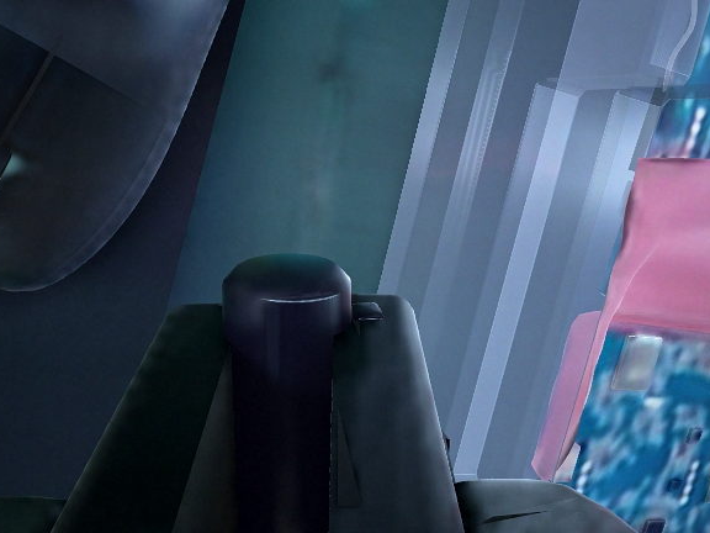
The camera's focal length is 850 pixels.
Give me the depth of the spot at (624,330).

around 21.2 cm

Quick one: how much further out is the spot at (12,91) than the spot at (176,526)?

around 10.2 cm

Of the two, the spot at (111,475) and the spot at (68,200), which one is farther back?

the spot at (68,200)

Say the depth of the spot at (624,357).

around 21.2 cm

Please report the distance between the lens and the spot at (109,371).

around 20.0 cm

